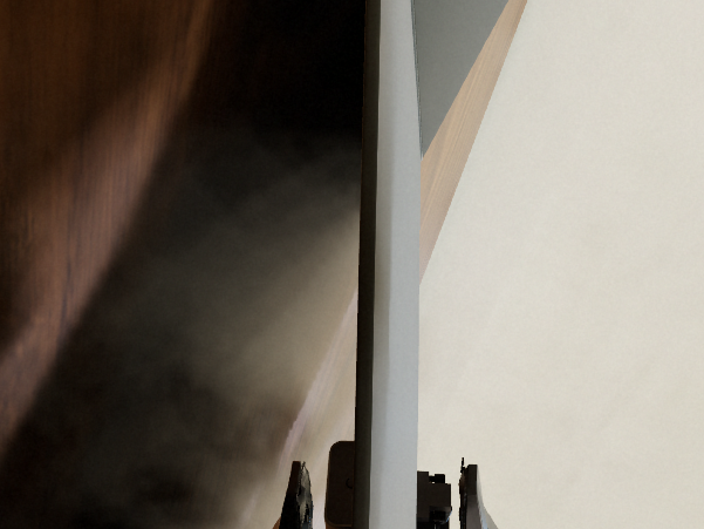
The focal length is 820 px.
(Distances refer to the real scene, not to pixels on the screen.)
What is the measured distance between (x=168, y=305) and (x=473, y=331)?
359 millimetres

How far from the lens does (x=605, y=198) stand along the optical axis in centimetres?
41.9

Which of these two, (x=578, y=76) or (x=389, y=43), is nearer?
(x=389, y=43)

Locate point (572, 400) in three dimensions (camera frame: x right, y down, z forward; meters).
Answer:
(0.138, 0.084, 0.496)

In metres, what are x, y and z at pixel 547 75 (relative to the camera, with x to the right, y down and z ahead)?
(0.098, -0.093, 0.400)

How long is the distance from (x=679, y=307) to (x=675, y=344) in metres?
0.025

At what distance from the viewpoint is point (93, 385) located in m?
0.150

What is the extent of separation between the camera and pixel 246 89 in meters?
0.151

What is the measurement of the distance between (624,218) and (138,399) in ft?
1.032

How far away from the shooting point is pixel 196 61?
13.0cm

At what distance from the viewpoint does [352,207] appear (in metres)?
0.260

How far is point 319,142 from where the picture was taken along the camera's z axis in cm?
20.2

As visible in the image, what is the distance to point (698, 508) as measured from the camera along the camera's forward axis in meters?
0.496

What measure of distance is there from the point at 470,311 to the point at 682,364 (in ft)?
0.417

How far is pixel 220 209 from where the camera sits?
6.51 inches

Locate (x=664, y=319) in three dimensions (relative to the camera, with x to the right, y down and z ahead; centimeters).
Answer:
(17.4, 3.0, 43.9)

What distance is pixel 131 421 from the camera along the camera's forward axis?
17.4 cm

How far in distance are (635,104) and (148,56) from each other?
1.050 feet

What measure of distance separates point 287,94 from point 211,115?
3.0cm

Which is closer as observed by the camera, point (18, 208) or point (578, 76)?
point (18, 208)
